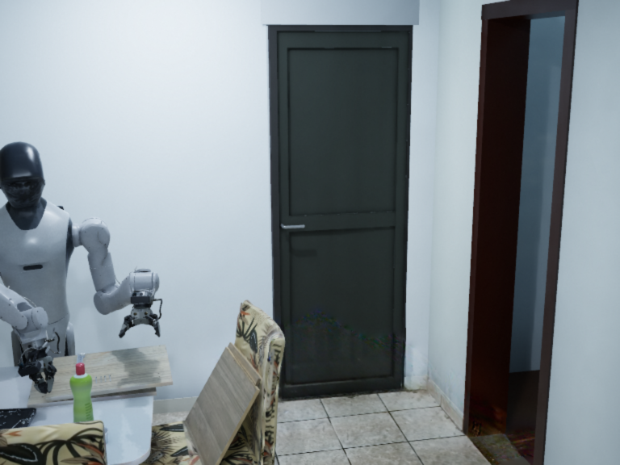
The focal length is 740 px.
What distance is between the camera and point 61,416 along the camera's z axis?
2488mm

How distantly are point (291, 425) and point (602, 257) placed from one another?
202.9 cm

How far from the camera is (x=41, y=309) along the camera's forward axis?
99.37 inches

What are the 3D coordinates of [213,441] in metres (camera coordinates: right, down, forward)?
(-0.352, 0.762, 2.702)

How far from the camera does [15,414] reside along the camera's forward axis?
2486 mm

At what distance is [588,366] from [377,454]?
134.1 cm

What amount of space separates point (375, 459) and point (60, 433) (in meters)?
2.04

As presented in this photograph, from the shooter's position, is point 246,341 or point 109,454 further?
point 246,341

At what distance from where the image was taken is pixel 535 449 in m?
3.14

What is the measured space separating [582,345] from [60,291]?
79.90 inches

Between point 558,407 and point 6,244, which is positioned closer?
point 6,244

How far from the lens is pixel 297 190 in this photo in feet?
13.30

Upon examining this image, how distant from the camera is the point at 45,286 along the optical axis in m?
2.89

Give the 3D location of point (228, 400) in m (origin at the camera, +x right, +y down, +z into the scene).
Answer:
(-0.306, 0.625, 2.760)

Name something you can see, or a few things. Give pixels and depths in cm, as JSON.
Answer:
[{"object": "light wooden board", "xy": [134, 377], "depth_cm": 270.2}, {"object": "black tray", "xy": [9, 419], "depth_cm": 245.3}, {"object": "dark door", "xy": [275, 144], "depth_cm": 394.5}]

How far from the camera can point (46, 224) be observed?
2.83m

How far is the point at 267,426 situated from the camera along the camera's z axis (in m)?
2.62

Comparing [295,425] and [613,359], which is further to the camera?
[295,425]
